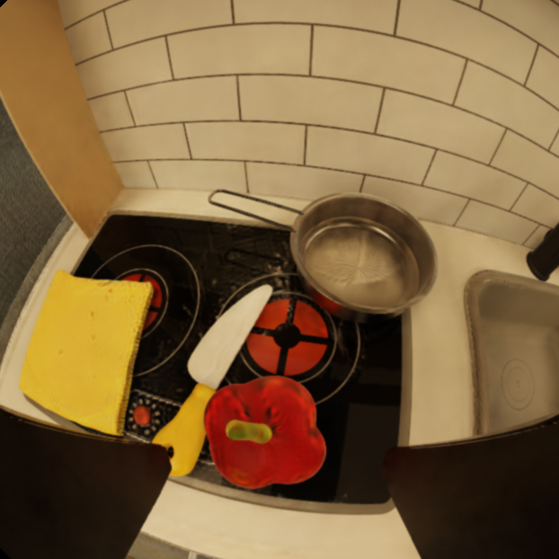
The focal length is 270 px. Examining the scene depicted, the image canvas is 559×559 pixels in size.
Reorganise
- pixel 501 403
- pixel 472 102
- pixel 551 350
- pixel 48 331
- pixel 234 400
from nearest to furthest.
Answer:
pixel 234 400, pixel 472 102, pixel 48 331, pixel 501 403, pixel 551 350

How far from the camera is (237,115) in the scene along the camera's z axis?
0.174 m

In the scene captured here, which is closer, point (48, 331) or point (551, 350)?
point (48, 331)

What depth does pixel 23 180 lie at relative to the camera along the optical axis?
0.241 metres

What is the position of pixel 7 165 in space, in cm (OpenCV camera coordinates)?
(-36.6, -15.1, 20.6)

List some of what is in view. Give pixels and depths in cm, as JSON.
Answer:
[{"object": "silver pot", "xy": [359, 257], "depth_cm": 19.2}, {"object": "red bell pepper", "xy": [268, 450], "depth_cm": 8.3}, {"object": "knife", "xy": [222, 347], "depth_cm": 15.4}]

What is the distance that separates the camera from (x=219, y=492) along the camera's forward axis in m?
0.112

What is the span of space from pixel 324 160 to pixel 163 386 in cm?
19.7

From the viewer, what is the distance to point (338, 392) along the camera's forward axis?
0.469ft

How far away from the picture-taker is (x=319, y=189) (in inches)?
8.74

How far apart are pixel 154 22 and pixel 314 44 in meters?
0.112

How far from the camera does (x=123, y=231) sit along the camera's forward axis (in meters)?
0.213

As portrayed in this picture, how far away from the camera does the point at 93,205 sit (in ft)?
0.697

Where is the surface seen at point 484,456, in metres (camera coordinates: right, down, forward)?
(0.036, 0.031, 0.030)

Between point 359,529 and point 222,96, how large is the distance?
0.292 meters

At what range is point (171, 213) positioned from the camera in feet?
0.727

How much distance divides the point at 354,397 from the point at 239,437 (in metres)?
0.092

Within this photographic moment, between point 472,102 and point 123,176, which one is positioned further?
point 123,176
